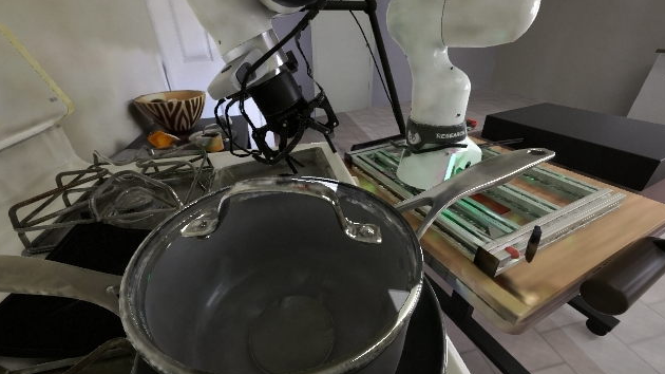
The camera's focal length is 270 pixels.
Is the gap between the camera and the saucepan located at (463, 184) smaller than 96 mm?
nope
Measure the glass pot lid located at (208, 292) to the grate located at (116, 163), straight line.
about 457 mm
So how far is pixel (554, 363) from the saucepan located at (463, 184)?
about 1349 mm
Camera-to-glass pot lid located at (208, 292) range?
about 129 mm
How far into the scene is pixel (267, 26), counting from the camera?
about 378 mm
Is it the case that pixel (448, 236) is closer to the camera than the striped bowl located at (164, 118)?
yep
